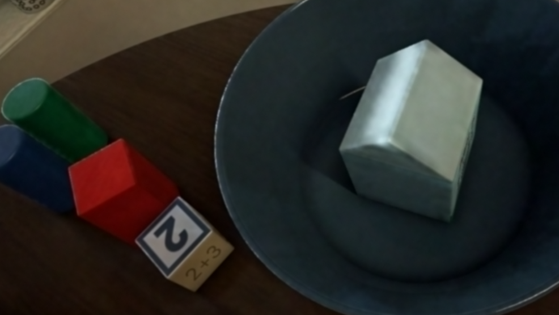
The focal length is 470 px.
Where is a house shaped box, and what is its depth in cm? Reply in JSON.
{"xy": [386, 140], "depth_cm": 18.1}
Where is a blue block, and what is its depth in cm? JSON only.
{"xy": [47, 178], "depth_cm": 26.4}
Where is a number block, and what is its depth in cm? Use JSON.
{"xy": [198, 240], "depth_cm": 22.7}
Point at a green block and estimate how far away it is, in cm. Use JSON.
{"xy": [72, 129], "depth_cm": 28.1}
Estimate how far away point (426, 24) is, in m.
0.260
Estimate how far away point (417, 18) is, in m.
0.259
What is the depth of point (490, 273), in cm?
19.6
